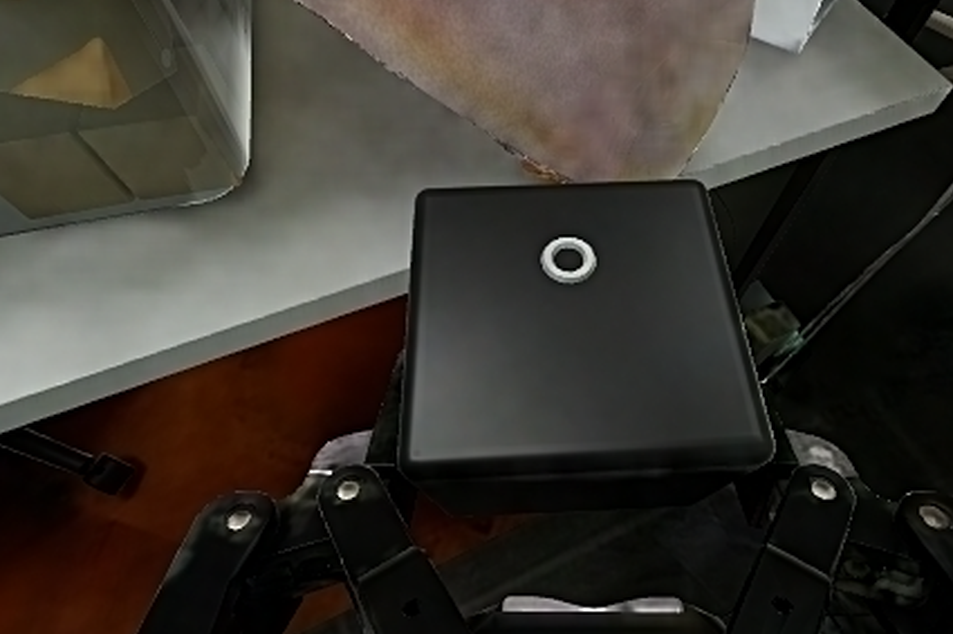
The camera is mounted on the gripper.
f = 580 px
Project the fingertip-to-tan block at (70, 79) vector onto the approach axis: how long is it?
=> approx. 4.3 inches
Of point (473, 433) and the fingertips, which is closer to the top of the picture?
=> the fingertips
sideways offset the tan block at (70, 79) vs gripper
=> 7.7 inches to the left
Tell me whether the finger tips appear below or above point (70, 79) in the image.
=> below
